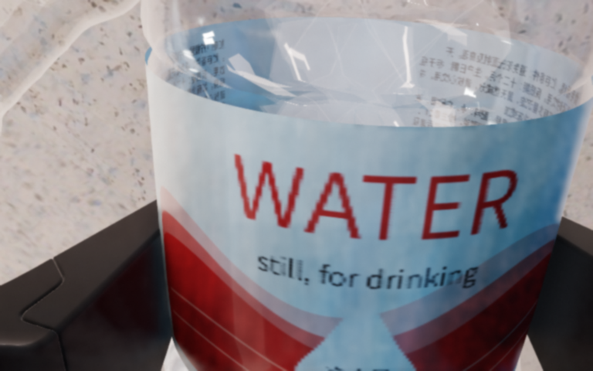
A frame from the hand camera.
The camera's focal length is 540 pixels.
est. distance the spot at pixel (99,30) to the spot at pixel (208,200) (millimetres) = 161
the spot at pixel (2,334) to the spot at pixel (452,311) dist (millimetres) = 50
distance between the spot at pixel (141,212) and the spot at pixel (347,297) (millimetres) = 43
the spot at pixel (99,30) depth (from camera) (millimetres) = 201
